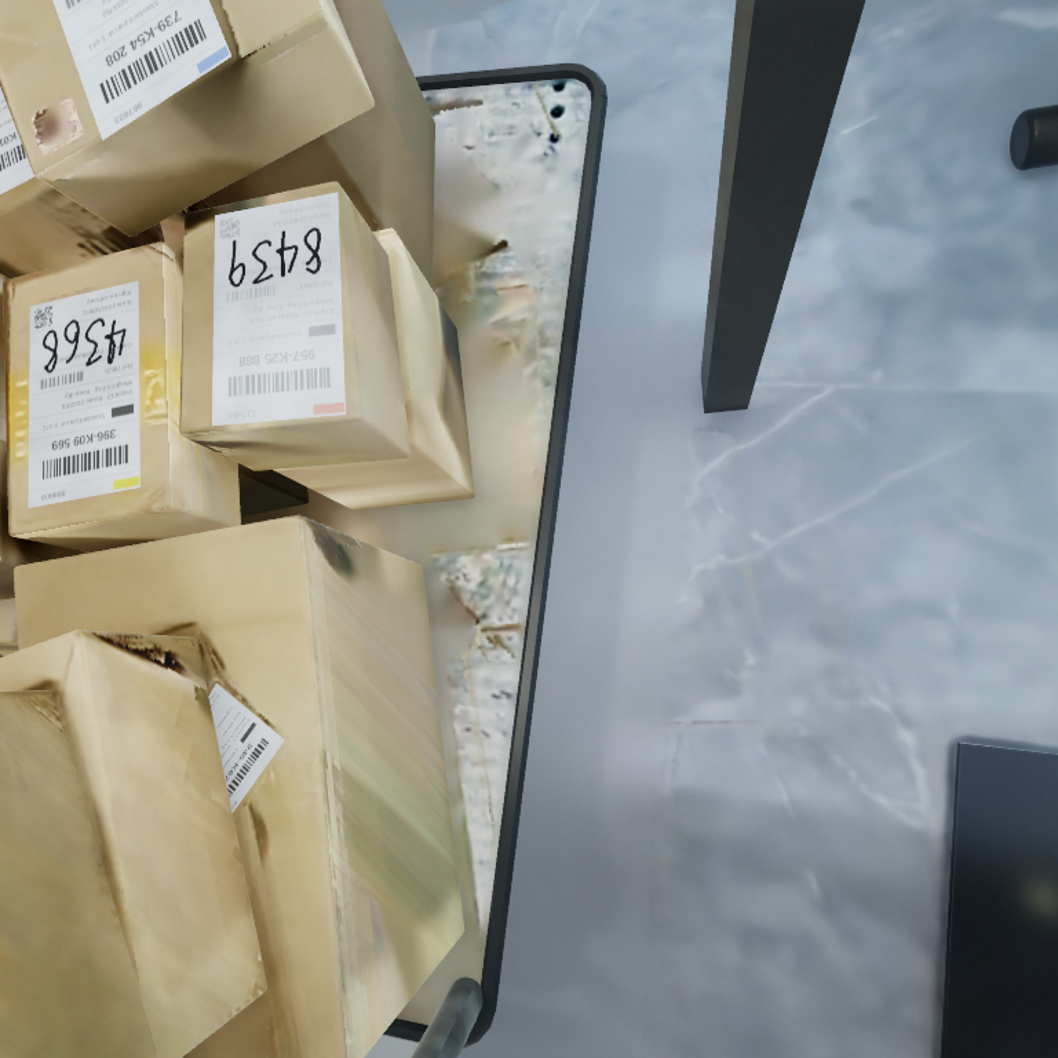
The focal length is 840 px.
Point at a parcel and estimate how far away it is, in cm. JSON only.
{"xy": [188, 969], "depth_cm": 37.4}
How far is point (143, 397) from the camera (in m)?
0.488
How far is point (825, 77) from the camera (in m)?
0.368
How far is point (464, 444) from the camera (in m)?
0.683
